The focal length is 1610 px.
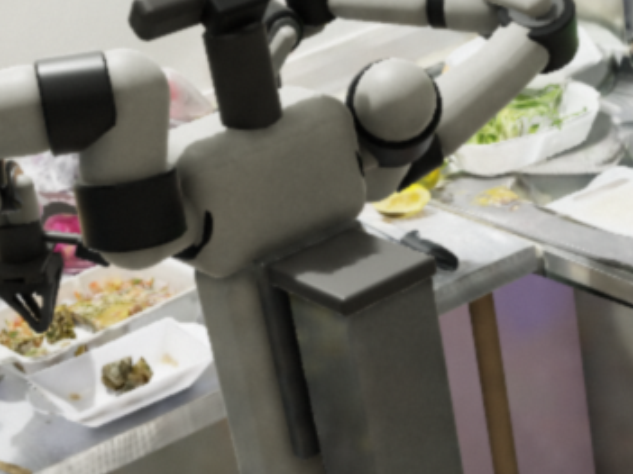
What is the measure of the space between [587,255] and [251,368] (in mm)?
663

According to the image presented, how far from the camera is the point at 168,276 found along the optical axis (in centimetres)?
215.0

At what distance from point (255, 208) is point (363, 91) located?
0.520 ft

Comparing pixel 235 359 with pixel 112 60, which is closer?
pixel 112 60

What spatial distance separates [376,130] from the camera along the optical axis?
1573 mm

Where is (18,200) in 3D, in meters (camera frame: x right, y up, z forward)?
(-0.324, 0.039, 1.782)

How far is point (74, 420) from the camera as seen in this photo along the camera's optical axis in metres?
1.827

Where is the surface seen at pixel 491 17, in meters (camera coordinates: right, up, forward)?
(0.200, 0.251, 1.845)

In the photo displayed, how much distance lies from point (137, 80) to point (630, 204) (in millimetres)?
1083

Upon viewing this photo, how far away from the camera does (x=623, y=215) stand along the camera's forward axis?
2.286 metres

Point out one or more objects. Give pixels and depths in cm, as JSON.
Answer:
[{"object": "white rectangular dish", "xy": [96, 404], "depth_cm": 192.0}]

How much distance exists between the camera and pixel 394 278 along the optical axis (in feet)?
4.769

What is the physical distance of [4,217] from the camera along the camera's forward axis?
1.824m

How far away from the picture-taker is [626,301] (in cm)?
203.0

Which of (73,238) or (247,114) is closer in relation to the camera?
(247,114)

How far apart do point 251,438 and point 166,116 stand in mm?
356

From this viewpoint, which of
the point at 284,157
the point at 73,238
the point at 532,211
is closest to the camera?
the point at 284,157

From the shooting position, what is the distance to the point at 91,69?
1428 millimetres
